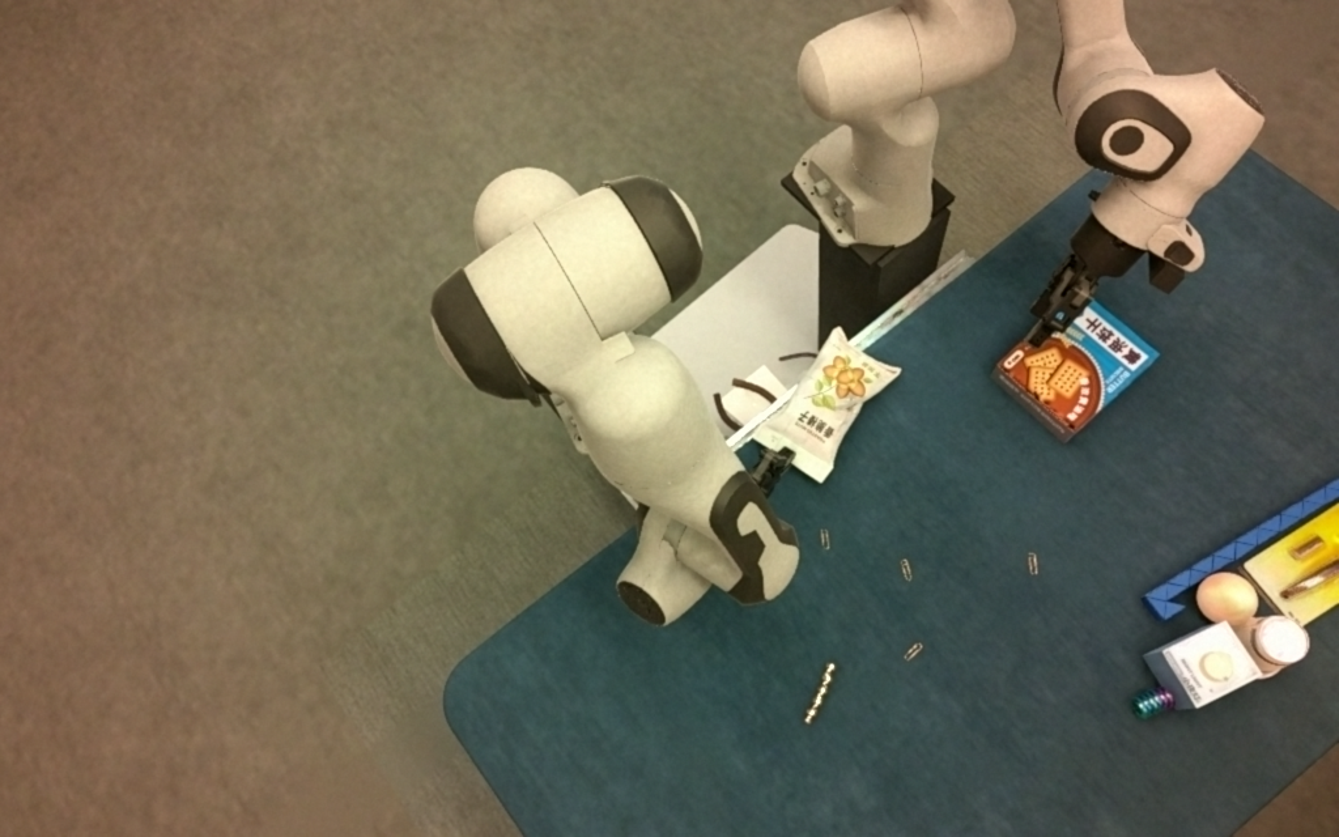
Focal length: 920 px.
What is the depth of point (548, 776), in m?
1.210
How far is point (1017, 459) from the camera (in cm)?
125.5
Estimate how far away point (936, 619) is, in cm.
120.2
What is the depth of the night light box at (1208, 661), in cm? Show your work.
Real size ≈ 10.5 cm
Edges: (1161, 686), (1242, 645)
Size in pixels = √((1242 − 1161)² + (686 − 645)²) = 91 px
Distance = focal length × real size ÷ size in pixels = 920 × 10.5 ÷ 91 = 106.2 cm
